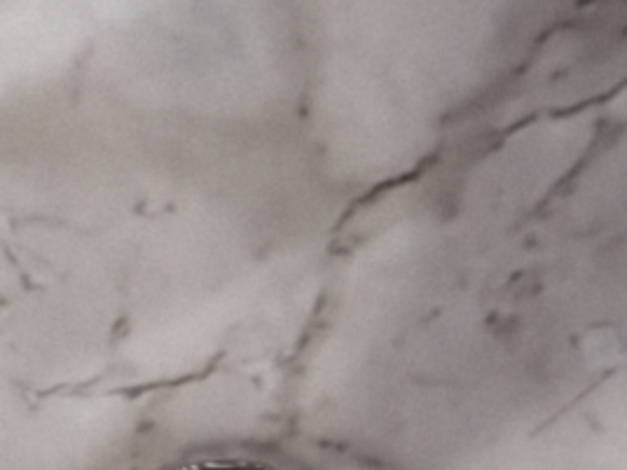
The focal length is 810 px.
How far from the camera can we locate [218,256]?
0.362 ft

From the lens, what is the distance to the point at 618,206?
103 mm

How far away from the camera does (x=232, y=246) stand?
0.11 m

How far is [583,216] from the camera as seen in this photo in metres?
0.10

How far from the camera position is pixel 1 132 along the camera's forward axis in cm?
10.7

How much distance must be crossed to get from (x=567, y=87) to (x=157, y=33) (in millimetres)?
50

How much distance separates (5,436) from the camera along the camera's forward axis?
124mm

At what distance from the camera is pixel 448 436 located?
117 mm

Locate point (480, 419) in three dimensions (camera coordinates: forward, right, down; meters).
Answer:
(0.116, 0.025, 0.027)

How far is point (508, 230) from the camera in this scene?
10.5cm

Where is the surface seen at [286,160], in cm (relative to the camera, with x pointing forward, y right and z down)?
(10.5, -0.3, -0.9)

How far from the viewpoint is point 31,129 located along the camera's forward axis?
0.349 ft

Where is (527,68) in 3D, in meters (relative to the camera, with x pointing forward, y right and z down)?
(0.098, 0.026, -0.020)
